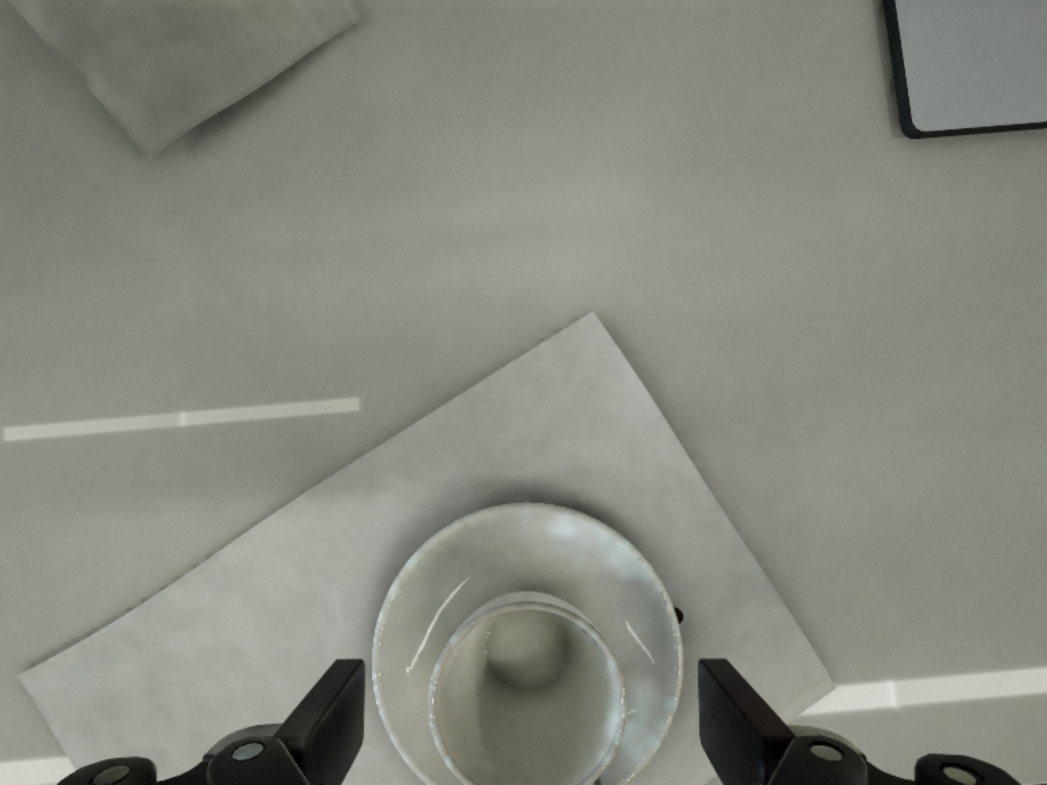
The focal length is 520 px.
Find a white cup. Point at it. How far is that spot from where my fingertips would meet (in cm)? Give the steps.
Where the fingertips would meet: at (532, 676), depth ≈ 14.6 cm
White cup: at (562, 720), depth ≈ 19.0 cm
Forward = object depth - fingertip depth = 19.0 - 14.6 = 4.4 cm
Right of the fingertips ≈ 1.2 cm
Down from the fingertips ≈ 4.0 cm
Total distance = √(forward² + right² + down²) = √(4.4² + 1.2² + 4.0²) = 6.1 cm
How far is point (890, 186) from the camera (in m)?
0.234
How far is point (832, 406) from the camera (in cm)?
22.7
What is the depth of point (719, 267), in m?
0.231
